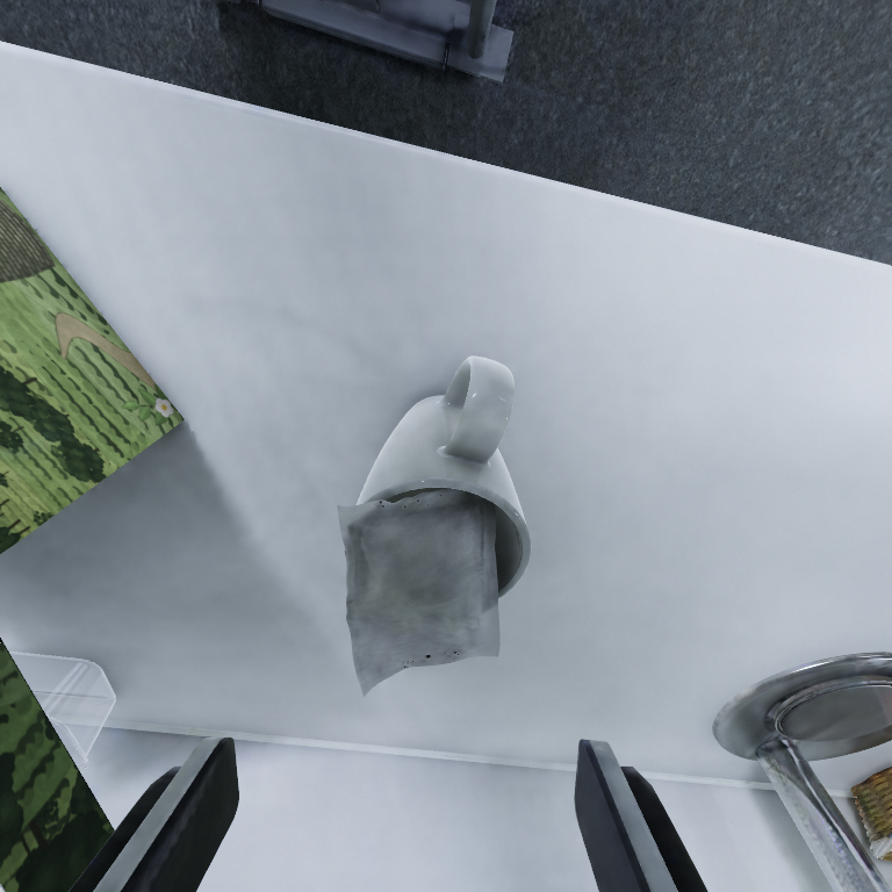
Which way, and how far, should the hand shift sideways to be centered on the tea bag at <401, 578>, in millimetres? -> 6 to the left
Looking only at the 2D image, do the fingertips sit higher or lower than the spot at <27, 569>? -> lower
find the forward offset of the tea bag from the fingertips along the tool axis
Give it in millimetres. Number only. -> 31
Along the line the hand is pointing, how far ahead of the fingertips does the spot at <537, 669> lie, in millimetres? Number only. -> 238
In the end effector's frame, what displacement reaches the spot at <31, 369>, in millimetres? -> 166 to the left, 104 up, 66 forward
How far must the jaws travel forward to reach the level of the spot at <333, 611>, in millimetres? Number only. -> 205
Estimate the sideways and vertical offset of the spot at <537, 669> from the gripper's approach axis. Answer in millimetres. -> 100 to the right, 171 down
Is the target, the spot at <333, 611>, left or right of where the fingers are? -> left
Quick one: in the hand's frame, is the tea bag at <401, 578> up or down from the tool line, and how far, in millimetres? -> 28 up
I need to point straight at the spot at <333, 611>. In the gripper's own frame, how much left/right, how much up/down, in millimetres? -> 86 to the left, 90 down
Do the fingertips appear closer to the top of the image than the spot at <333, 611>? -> no
